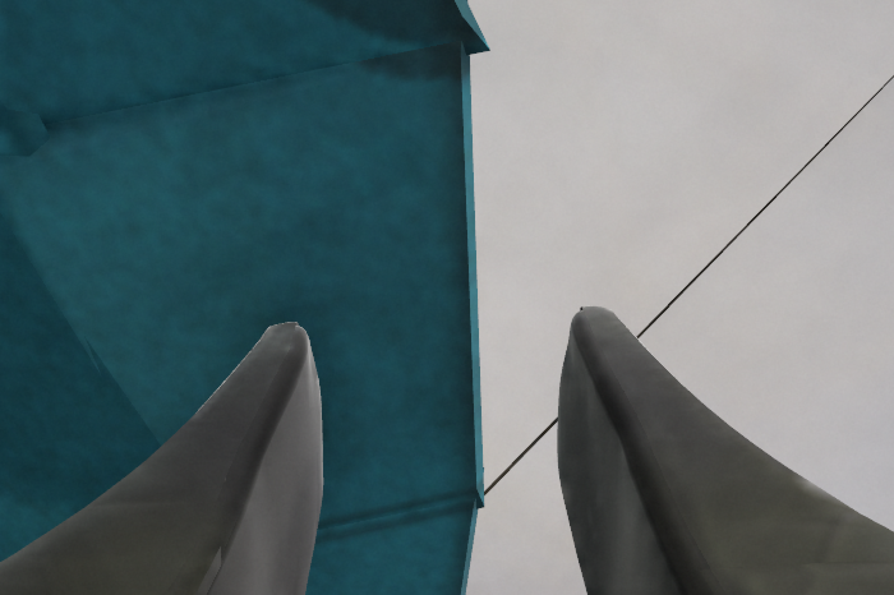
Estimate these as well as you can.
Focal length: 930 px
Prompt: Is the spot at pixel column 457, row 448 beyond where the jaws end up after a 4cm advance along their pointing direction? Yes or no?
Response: no

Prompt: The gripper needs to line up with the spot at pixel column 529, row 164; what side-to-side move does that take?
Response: right 4.6cm

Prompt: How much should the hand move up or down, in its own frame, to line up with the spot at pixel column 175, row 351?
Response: down 1.1cm

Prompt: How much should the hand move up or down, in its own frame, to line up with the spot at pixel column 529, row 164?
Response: down 10.5cm

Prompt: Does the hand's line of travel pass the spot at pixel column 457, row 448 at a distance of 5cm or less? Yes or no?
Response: yes

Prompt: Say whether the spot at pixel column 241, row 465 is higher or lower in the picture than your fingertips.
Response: lower

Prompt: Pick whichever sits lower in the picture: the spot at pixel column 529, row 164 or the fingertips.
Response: the fingertips

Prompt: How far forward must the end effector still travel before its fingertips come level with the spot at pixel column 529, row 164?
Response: roughly 35.0cm

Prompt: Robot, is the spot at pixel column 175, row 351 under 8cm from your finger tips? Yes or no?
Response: yes

